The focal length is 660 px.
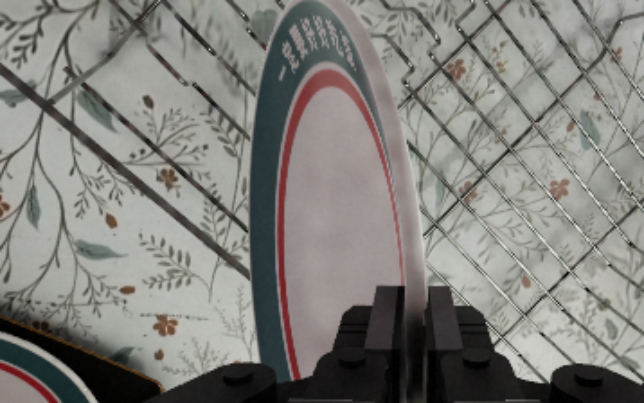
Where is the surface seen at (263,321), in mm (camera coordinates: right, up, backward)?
(-25, -53, -295)

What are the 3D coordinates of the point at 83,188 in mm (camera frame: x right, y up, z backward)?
(-154, 8, -463)

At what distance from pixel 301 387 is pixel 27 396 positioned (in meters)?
0.421

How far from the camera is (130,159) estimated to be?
46.2 centimetres

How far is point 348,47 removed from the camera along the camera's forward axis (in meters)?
0.179

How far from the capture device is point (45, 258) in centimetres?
47.1

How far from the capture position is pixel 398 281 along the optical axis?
16.8 cm

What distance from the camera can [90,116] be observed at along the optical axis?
453 millimetres

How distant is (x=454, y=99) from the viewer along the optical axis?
18.84 inches

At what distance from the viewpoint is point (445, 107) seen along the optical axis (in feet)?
1.572

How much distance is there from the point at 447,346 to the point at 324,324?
0.125m

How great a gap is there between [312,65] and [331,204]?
0.046m

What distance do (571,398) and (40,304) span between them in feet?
1.461

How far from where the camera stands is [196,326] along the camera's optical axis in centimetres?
49.5

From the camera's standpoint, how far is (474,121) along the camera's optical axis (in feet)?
1.588

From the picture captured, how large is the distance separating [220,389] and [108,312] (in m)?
0.404

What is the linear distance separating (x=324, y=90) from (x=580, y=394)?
0.145 metres

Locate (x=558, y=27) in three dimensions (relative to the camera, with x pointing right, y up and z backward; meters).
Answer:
(0.173, 0.127, -0.475)
